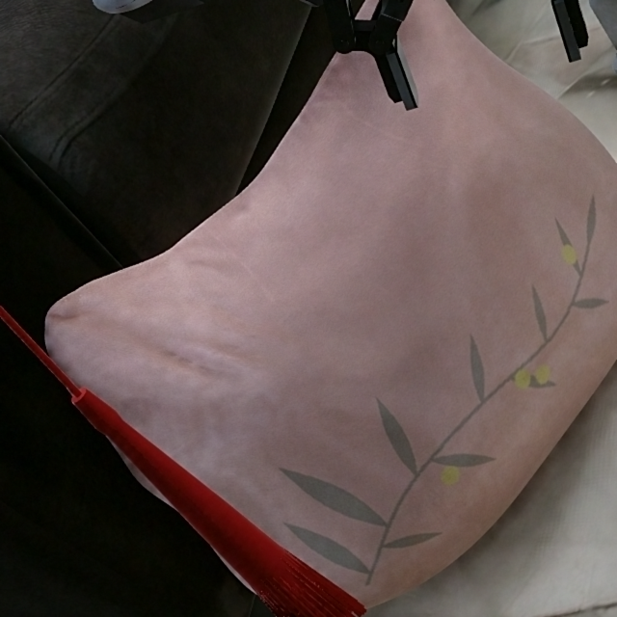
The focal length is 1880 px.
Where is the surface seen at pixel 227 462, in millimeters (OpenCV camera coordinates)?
(-55, 103, 1261)

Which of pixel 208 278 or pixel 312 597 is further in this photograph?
pixel 208 278

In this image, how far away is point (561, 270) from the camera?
133.6 centimetres

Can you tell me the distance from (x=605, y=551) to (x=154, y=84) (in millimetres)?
489

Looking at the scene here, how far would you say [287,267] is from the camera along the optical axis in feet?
4.205

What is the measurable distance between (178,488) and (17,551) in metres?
0.708

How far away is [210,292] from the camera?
1274 mm

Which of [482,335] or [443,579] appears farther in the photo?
[443,579]

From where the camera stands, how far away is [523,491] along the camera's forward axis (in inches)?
55.16

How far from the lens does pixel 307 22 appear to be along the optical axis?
1.694m

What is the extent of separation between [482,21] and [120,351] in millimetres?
856

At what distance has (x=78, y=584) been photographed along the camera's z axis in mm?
1289

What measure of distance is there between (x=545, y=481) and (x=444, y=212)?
22.9 centimetres

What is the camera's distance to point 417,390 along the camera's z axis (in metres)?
1.279

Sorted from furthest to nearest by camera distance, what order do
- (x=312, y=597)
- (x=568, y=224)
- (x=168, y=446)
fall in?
(x=568, y=224)
(x=168, y=446)
(x=312, y=597)

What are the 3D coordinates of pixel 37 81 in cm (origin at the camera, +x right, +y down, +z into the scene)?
(-19.9, -16.7, 137.8)

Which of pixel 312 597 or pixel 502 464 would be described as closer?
pixel 312 597

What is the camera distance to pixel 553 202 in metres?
1.350

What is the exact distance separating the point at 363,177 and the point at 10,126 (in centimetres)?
25.8

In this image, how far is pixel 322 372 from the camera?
4.139 feet

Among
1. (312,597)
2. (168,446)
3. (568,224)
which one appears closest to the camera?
(312,597)

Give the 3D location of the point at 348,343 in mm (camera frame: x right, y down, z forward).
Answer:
(27, 24, 1269)

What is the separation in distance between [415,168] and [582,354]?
0.594 feet
